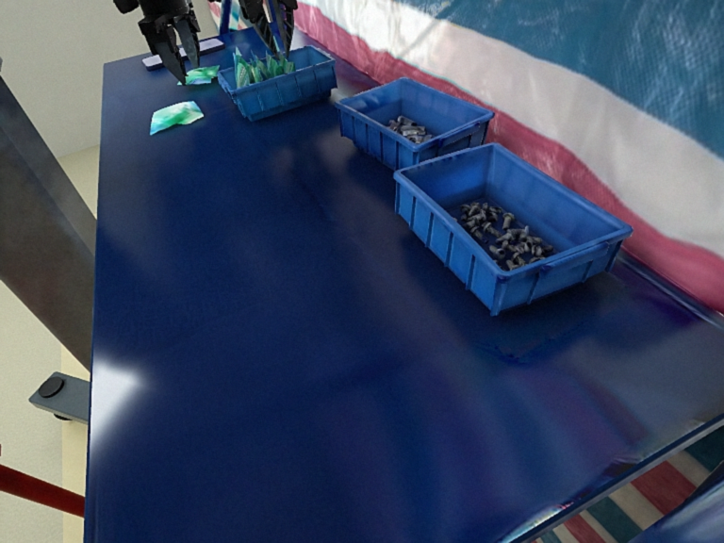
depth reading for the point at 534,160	431 mm
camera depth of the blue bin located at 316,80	602 mm
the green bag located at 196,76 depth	725 mm
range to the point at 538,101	413 mm
